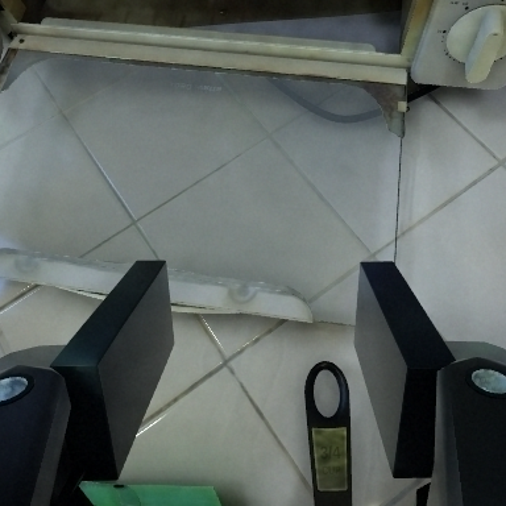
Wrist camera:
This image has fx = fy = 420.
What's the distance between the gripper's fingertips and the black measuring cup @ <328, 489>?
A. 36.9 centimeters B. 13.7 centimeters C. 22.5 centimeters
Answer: B
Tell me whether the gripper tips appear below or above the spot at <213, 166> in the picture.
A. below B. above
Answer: A
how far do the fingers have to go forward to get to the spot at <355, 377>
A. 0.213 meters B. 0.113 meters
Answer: B
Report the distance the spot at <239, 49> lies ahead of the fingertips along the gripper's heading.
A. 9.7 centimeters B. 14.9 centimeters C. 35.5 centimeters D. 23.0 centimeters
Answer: D
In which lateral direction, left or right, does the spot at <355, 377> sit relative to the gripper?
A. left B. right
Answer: B
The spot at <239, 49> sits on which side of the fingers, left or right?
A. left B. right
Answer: A
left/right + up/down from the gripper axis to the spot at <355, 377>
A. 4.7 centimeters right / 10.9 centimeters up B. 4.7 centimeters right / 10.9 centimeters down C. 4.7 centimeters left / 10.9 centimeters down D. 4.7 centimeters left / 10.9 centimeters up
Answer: B
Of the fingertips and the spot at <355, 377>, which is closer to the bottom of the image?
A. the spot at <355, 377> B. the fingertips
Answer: A
